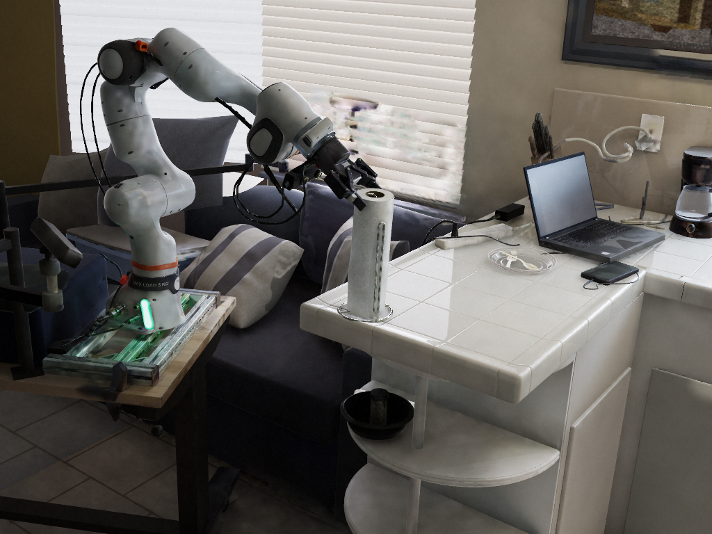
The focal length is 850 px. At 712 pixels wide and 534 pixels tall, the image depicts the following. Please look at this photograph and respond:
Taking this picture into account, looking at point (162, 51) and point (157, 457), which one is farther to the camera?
point (157, 457)

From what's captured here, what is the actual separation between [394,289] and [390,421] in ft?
1.084

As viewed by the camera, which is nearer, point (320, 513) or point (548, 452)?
point (548, 452)

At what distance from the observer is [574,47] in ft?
9.187

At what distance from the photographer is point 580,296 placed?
2.093m

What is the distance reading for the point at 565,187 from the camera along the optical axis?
8.343 feet

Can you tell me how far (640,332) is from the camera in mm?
2324

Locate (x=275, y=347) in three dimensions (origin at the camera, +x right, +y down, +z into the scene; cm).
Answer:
(-27.4, 27.4, 289.2)

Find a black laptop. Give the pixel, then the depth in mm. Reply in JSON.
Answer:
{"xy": [564, 199], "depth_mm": 2533}

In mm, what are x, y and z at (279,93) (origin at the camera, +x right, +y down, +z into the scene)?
(-165, -375, 1829)

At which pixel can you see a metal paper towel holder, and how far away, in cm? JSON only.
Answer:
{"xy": [376, 320], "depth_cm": 189.6}

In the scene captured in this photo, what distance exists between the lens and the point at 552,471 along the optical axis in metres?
2.047

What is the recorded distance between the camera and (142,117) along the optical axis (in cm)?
203.6

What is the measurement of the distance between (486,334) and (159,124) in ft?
6.298

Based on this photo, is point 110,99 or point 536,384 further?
point 110,99

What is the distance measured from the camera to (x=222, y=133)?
3.278 meters

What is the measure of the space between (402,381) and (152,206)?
79.1 centimetres

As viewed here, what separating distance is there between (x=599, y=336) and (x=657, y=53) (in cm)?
109.2

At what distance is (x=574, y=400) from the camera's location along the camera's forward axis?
2010 mm
